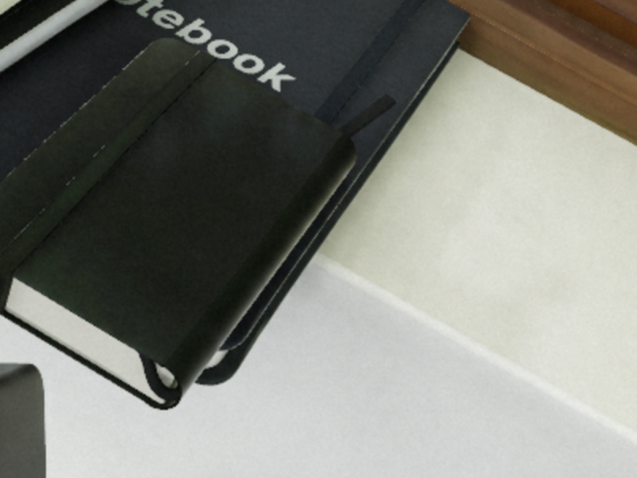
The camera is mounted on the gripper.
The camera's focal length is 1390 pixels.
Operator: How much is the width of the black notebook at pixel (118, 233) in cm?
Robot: About 6.9 cm.
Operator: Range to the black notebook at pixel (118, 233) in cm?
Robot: About 34.9 cm.
